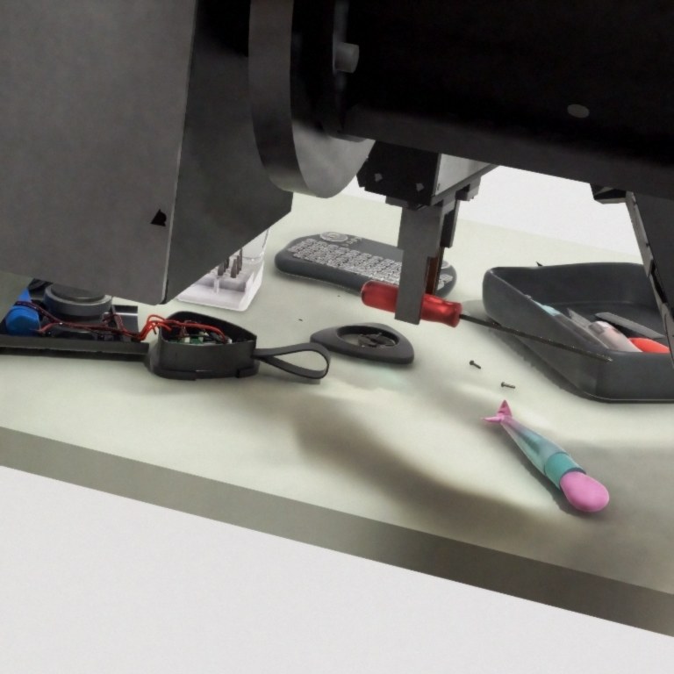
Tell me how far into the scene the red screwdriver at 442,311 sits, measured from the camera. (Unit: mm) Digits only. 1178
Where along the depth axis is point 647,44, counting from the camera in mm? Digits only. 626
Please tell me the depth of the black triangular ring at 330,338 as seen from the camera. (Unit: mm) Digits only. 1294
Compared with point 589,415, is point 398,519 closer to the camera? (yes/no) Yes
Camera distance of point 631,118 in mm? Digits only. 649
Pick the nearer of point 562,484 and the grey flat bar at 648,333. point 562,484
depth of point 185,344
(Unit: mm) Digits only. 1193
